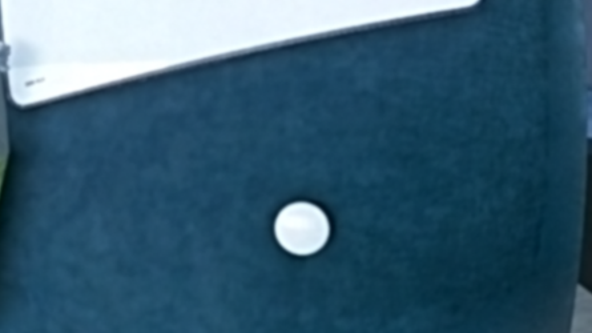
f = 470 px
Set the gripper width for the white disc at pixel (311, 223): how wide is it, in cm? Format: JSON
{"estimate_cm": 2.8}

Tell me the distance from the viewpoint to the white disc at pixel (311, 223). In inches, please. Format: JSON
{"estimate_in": 9.6}

